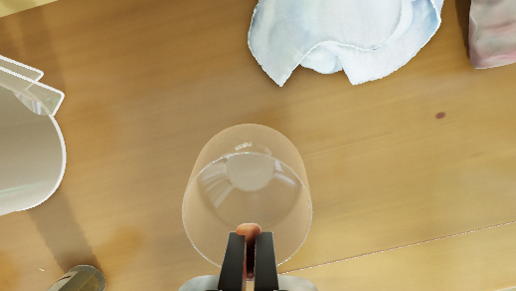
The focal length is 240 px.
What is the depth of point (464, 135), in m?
0.230
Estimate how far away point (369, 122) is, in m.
0.227
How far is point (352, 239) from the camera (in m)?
0.253
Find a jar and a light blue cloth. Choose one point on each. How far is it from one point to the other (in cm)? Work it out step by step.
Jar: pixel (80, 283), depth ~ 23.5 cm
Light blue cloth: pixel (391, 10), depth ~ 19.7 cm
Offset in the image plane ~ 37.1 cm
Depth offset = 23.5 - 19.7 = 3.8 cm
Total distance = sqrt(offset in the image plane**2 + depth offset**2) = sqrt(37.1**2 + 3.8**2) = 37.3 cm
